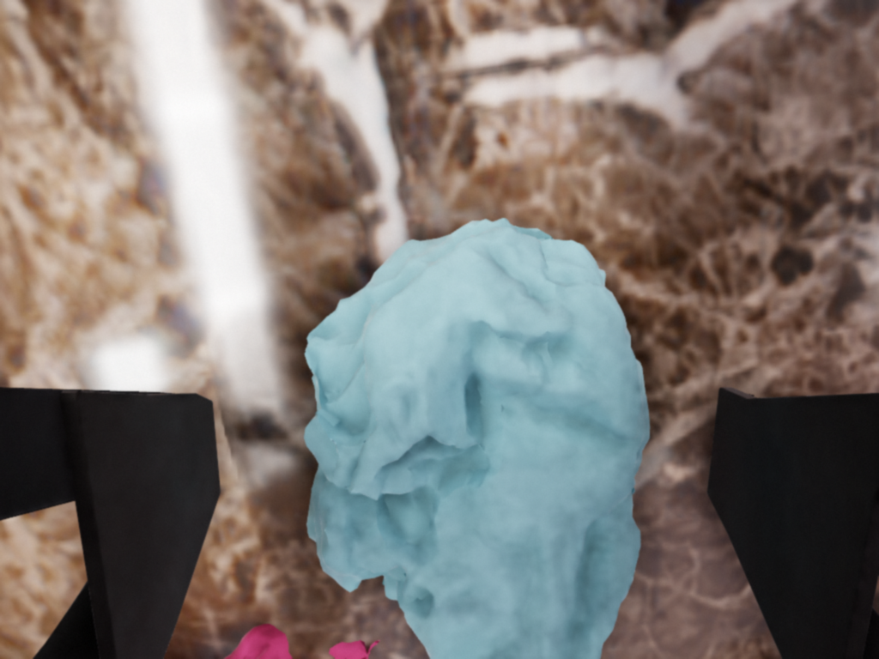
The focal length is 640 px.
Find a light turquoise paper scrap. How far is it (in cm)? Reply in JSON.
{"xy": [487, 443], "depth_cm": 7.9}
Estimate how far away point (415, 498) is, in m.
0.083
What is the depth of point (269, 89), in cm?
8.6
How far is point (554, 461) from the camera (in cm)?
7.8
